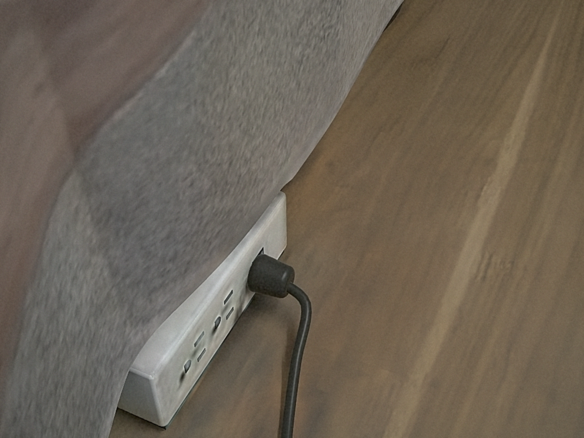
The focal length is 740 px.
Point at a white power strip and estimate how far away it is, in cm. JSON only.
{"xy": [165, 352], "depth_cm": 34.3}
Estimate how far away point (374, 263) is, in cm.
45.2
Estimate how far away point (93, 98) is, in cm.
24.9
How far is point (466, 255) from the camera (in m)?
0.458
